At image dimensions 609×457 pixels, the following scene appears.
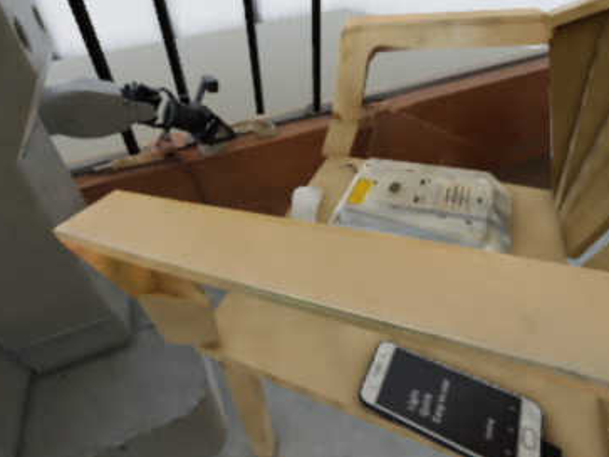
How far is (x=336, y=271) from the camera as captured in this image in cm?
13.7

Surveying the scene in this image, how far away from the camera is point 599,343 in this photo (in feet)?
0.36

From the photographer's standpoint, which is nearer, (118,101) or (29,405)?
(29,405)

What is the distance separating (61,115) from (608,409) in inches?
32.88

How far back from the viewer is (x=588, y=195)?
0.49 meters

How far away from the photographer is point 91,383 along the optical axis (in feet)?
1.66

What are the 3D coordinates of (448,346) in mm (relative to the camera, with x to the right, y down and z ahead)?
(45, 39, 114)

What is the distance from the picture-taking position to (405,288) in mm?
128

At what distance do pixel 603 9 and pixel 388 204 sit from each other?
0.32 metres

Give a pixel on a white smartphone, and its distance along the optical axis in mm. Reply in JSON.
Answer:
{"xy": [432, 412], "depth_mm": 316}

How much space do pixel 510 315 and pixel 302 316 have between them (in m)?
0.31

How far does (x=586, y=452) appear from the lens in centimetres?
30.3

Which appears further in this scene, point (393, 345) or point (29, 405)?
point (29, 405)

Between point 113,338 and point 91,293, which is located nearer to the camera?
point 91,293

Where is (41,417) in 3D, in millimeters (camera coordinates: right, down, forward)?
(-399, 285, 466)

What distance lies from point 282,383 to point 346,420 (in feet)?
1.43

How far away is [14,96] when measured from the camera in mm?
307

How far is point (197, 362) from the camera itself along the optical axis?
537mm
